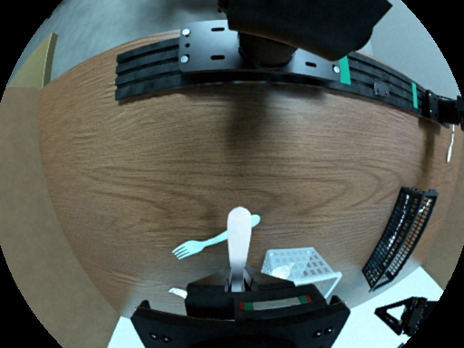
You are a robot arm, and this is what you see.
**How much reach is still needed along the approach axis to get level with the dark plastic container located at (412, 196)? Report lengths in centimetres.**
6.2 centimetres.

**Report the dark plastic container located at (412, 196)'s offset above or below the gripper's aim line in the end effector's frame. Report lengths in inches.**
1.8 inches up.

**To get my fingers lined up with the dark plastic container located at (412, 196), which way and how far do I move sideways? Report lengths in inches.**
15.3 inches right.

